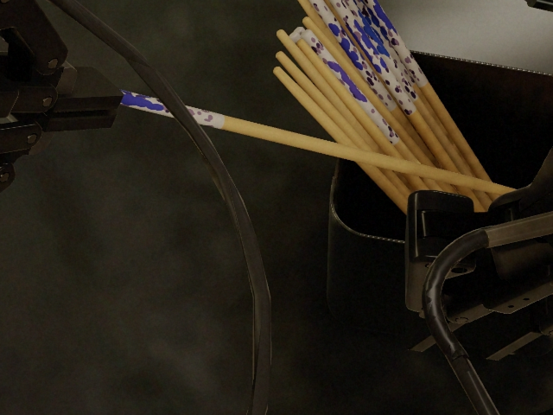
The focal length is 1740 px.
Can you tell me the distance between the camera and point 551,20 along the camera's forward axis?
3.458 ft

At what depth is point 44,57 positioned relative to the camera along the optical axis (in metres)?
0.647

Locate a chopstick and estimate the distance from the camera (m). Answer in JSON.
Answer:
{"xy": [486, 186], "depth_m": 0.797}

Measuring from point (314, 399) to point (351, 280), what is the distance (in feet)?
0.265

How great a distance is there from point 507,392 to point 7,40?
397 millimetres

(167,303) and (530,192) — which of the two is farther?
(167,303)

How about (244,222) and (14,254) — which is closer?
(244,222)

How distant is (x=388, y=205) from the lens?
98.7cm

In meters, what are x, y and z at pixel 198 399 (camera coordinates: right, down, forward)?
(-0.042, 0.103, 0.931)

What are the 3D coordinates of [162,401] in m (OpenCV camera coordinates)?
(-0.061, 0.104, 0.929)

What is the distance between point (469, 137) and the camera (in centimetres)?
95.0

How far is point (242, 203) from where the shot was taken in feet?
1.904

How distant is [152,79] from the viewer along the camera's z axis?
23.51 inches

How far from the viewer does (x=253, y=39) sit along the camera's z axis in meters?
1.035

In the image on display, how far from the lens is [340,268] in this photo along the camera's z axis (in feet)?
2.913

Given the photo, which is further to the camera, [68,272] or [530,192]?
[68,272]

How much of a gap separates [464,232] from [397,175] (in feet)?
0.913

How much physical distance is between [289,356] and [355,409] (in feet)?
0.152
